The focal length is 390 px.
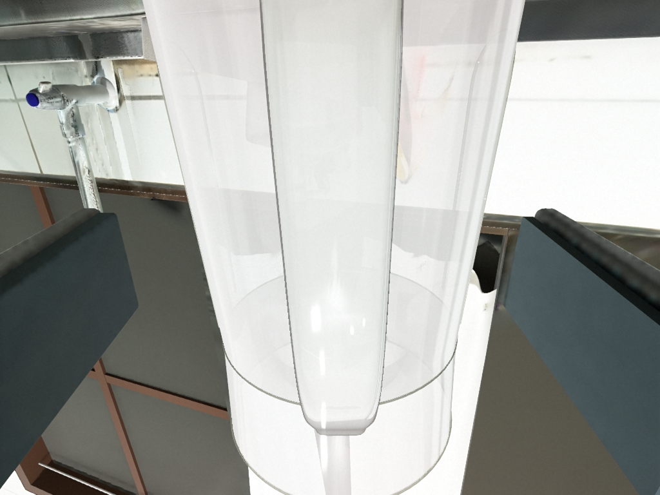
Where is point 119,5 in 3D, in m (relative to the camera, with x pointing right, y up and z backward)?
(-0.178, 0.205, -0.333)

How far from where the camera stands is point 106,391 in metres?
1.01

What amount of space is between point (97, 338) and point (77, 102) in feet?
1.74

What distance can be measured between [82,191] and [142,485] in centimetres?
103.1

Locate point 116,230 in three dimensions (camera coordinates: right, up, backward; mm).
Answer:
(-40, 3, -75)

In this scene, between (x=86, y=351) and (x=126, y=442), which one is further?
(x=126, y=442)

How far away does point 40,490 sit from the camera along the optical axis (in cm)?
125.9

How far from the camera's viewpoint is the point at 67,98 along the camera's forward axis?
1.530ft

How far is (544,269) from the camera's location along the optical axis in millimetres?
67

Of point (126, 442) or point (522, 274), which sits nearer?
point (522, 274)

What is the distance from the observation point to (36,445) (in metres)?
1.27

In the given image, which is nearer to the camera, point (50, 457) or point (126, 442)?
point (126, 442)

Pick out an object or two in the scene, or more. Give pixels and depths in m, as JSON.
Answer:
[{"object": "chrome tap", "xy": [77, 140], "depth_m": 0.492}, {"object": "faucet fitting", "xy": [33, 98], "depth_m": 0.437}]

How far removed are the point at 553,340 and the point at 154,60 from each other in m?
0.40

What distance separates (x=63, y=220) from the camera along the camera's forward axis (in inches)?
2.69

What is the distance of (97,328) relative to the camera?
68mm

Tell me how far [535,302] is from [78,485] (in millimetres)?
1649

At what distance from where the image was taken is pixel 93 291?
2.65 inches
